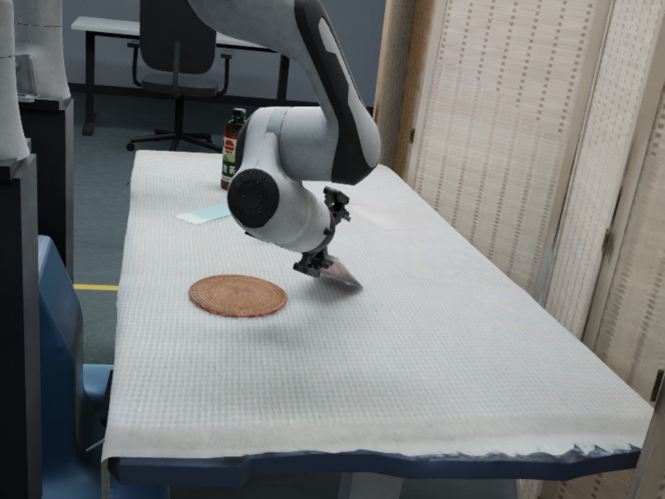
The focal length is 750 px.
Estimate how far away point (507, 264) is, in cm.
207.7
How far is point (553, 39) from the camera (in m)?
1.875
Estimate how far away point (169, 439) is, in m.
0.833
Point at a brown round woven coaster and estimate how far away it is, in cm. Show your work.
Position in the image: (247, 304)
Opposite edges: (188, 296), (287, 296)
Size in pixels = 287 - 188 = 99 px
True size ≈ 15.9 cm
Distance = focal length × true size / size in pixels = 750 × 15.9 / 99 = 120.5 cm
